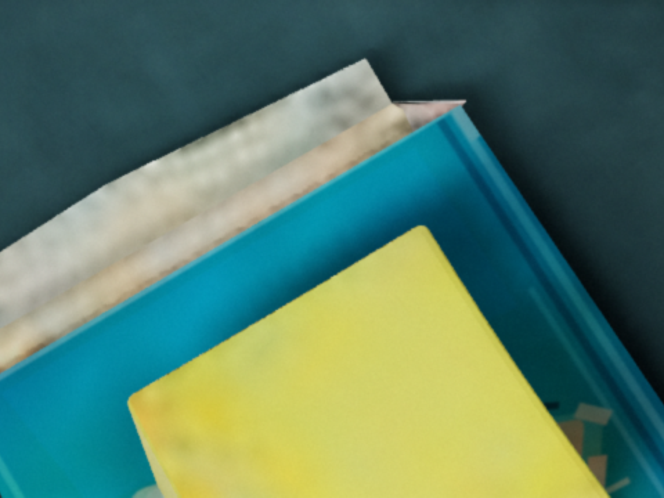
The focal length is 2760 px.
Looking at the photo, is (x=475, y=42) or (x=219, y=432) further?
(x=475, y=42)

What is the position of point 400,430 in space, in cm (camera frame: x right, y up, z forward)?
(1.4, -3.6, 54.5)

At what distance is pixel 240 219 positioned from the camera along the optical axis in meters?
0.653

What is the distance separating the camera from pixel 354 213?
0.634 metres

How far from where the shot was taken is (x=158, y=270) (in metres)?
0.650

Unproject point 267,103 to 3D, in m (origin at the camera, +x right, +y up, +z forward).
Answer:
(-0.016, 0.035, 0.671)

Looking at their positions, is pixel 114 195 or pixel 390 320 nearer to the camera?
pixel 390 320

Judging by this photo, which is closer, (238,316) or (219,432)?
(219,432)

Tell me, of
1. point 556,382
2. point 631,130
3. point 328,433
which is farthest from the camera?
point 631,130

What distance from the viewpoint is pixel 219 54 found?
675mm

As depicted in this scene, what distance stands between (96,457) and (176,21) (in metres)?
0.119

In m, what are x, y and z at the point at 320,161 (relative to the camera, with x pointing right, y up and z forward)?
(-0.003, 0.021, 0.655)

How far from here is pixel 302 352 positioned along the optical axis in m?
0.551

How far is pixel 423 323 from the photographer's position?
0.552 meters

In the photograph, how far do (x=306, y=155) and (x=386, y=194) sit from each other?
0.028 metres

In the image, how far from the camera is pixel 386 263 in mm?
556

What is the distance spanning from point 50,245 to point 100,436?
0.049m

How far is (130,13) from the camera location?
67.9cm

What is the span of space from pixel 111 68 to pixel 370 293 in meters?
0.145

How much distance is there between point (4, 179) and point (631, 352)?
0.156 metres

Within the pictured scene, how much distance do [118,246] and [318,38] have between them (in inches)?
2.98

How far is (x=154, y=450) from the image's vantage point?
54.7 cm

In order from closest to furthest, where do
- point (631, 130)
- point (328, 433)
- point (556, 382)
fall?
1. point (328, 433)
2. point (556, 382)
3. point (631, 130)
